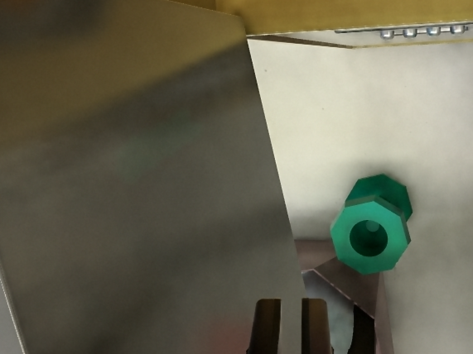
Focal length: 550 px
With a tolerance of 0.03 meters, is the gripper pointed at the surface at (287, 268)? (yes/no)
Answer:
No.
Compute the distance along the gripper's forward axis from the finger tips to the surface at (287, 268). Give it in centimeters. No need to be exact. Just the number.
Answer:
19
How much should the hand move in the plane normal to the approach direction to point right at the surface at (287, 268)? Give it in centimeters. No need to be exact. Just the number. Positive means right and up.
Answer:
-1, -6
